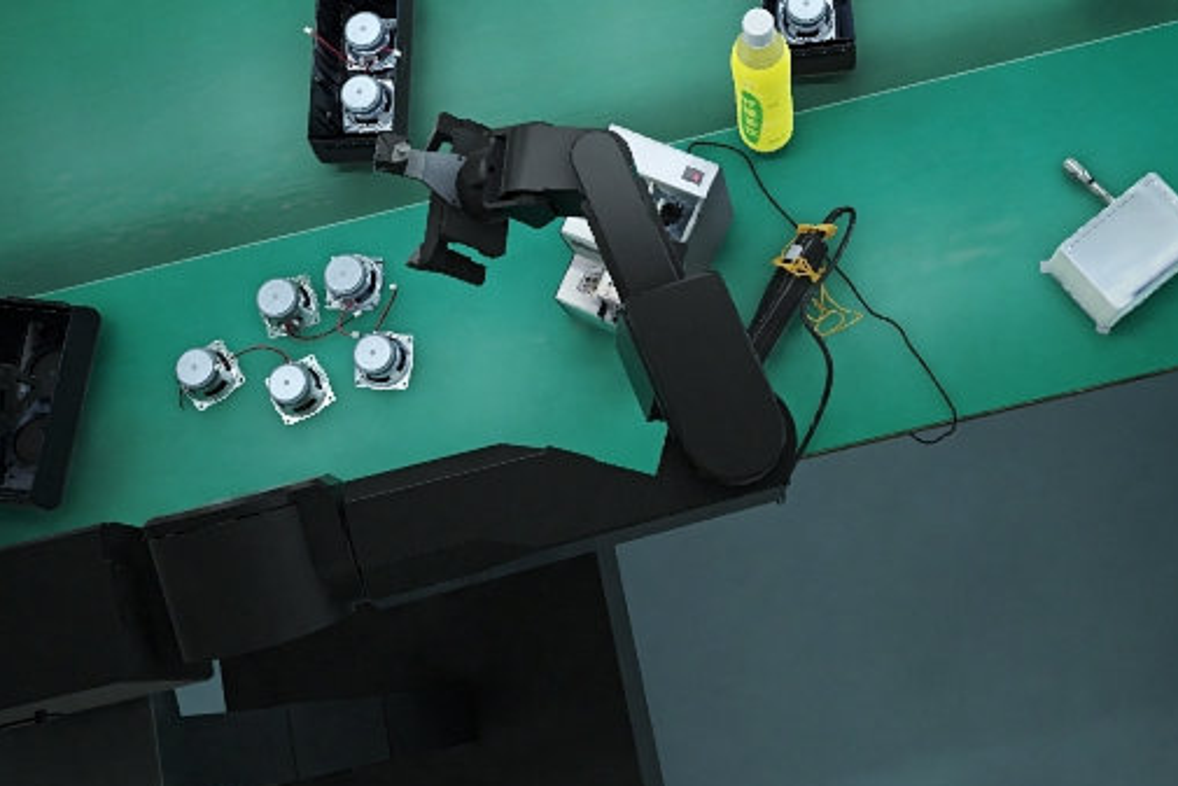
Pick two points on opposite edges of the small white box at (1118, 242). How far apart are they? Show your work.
Real size ≈ 10.1 cm
Opposite edges: (1096, 215), (1156, 288)
Size in pixels = √((1156 − 1096)² + (288 − 215)²) = 94 px
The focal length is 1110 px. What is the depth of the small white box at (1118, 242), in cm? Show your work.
Depth = focal length × real size ÷ size in pixels = 1110 × 10.1 ÷ 94 = 119.3 cm
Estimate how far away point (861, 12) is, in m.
1.291
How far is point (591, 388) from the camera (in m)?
1.228
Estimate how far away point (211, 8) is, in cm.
134.0
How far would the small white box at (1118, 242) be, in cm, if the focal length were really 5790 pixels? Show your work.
Depth = focal length × real size ÷ size in pixels = 5790 × 10.1 ÷ 94 = 622.1 cm
